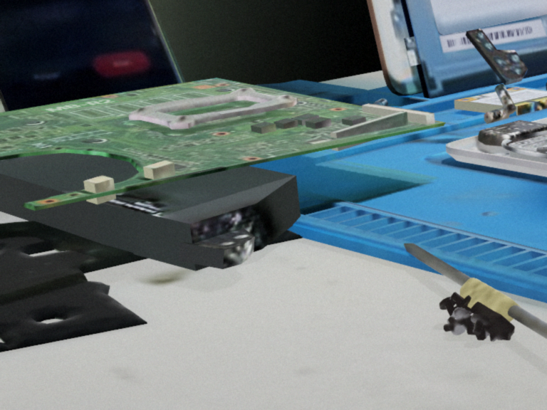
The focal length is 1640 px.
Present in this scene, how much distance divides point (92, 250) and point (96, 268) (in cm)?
1.4

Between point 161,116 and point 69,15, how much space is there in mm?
110

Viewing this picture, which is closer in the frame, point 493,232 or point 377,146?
point 493,232

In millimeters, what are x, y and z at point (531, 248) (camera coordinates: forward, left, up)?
(423, -66, -11)

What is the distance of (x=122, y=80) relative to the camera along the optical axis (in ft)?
1.98

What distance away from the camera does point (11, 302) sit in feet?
1.36

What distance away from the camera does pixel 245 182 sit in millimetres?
465

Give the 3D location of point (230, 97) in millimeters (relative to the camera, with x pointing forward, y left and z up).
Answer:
(535, 14, 35)

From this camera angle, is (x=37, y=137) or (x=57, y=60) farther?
(x=57, y=60)

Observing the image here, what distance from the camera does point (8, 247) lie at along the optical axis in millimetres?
470

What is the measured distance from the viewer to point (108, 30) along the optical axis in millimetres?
607

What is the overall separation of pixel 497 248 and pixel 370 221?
4.8 cm

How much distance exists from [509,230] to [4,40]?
219mm

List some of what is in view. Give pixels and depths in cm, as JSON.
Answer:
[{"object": "green motherboard", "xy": [297, 126], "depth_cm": 50.4}, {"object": "thin black-handled screwdriver", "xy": [474, 307], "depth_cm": 37.7}, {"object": "black flat sheet", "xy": [82, 307], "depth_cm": 40.8}]

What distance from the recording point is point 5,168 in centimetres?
51.8

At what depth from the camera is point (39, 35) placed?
0.59 m

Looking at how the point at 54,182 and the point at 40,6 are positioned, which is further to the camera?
the point at 40,6

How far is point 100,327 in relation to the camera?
1.290 ft
